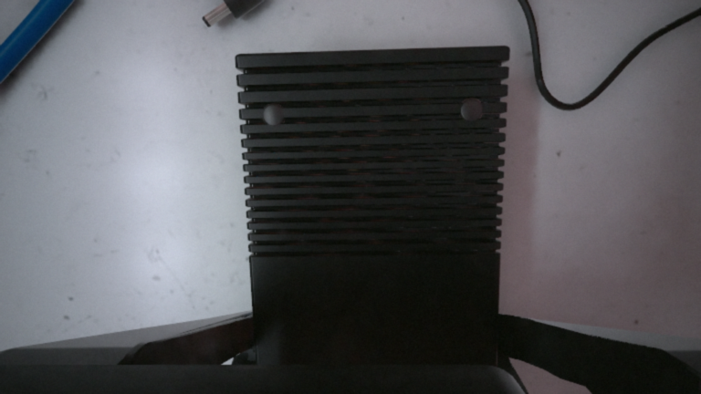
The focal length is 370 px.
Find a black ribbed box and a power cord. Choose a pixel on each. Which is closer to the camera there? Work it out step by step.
Black ribbed box: at (372, 289), depth: about 9.9 cm
Power cord: at (532, 21), depth: about 12.0 cm
Comparison: 9.9 < 12.0
Answer: black ribbed box
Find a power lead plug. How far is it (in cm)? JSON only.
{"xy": [221, 10], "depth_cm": 12.0}
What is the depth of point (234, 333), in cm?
8.6
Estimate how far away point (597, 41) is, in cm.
12.6
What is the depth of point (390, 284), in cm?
9.8
